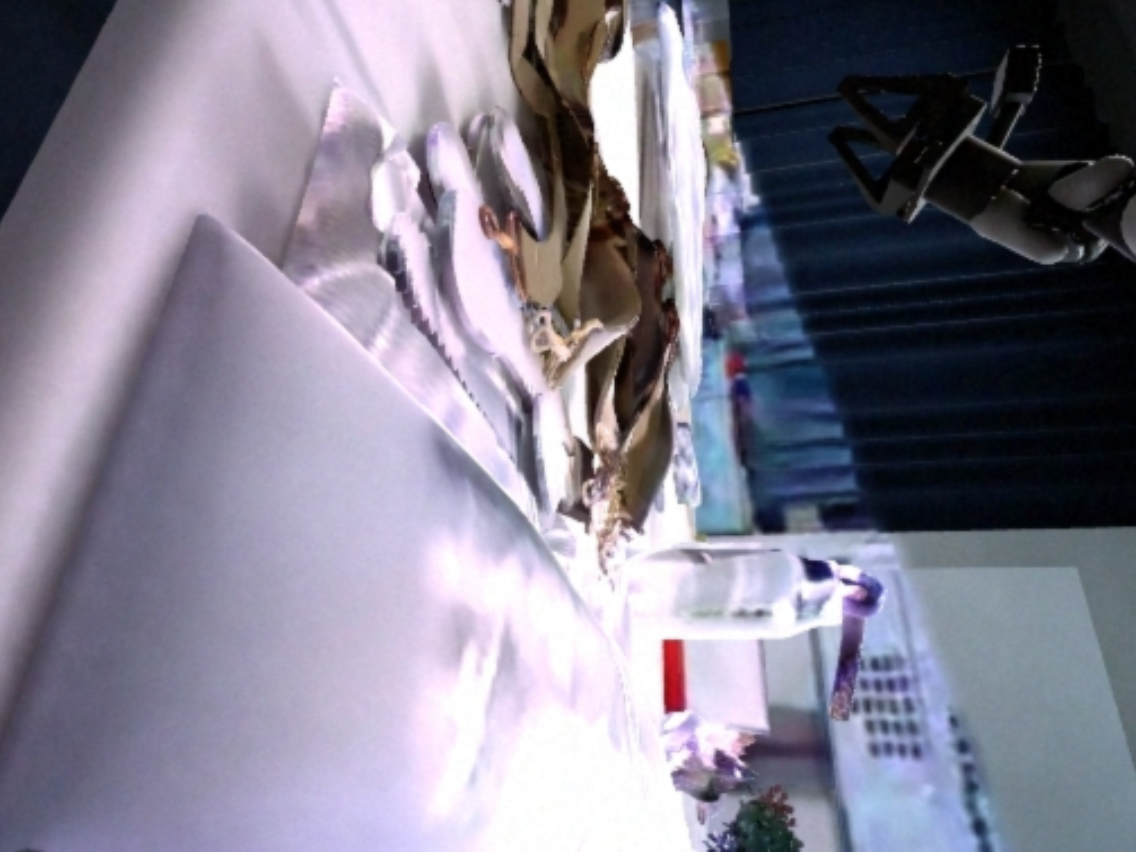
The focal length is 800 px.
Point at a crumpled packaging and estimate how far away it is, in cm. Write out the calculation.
Location: (689, 764)
Edges: (709, 723), (709, 801)
Apparent size = 801 - 723 = 78 px
Actual size ≈ 11.2 cm
Distance = focal length × actual size / apparent size = 800 × 11.2 / 78 = 114.9 cm
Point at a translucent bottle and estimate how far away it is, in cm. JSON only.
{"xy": [692, 588], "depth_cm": 69.3}
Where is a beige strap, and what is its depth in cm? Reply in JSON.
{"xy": [570, 310], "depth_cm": 53.0}
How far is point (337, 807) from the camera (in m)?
0.18
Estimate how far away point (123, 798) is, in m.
0.15
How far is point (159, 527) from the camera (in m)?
0.17
